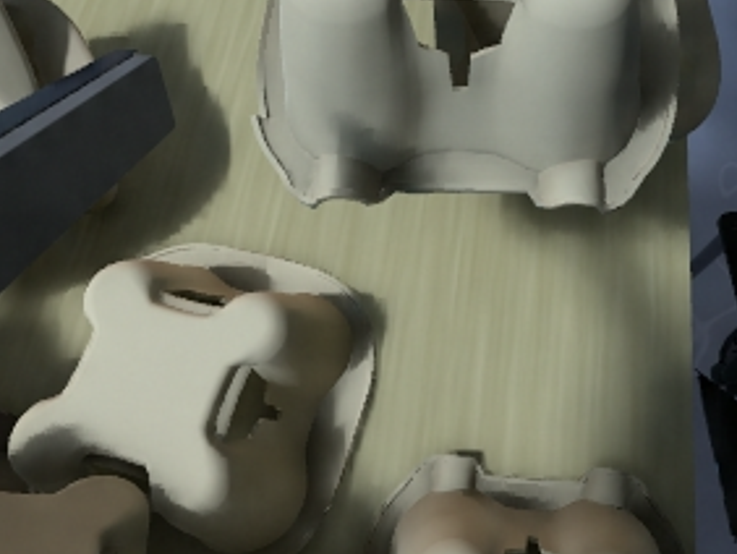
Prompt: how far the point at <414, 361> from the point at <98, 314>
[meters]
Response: Approx. 0.102 m

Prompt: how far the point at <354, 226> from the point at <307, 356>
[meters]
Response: Approx. 0.063 m

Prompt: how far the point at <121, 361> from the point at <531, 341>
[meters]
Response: Approx. 0.132 m

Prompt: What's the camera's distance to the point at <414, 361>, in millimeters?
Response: Approx. 231 mm

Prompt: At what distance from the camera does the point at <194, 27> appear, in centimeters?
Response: Approx. 29.3 cm

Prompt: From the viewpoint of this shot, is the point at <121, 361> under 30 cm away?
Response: Yes

